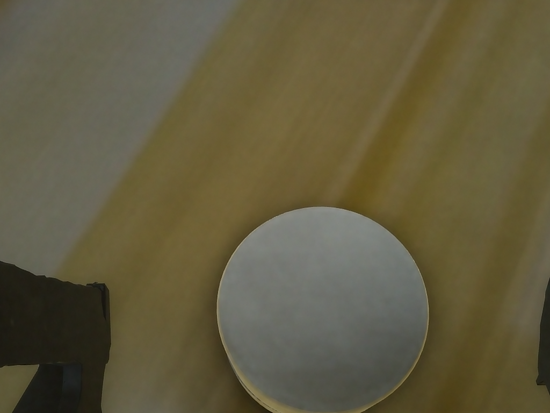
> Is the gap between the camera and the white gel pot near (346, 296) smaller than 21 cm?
yes
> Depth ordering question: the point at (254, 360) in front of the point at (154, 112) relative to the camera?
yes
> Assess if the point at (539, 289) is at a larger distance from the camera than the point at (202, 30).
no
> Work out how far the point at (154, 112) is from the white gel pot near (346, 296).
around 6.8 cm
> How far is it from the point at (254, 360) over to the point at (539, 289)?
around 6.5 cm
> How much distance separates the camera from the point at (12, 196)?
around 13.6 cm
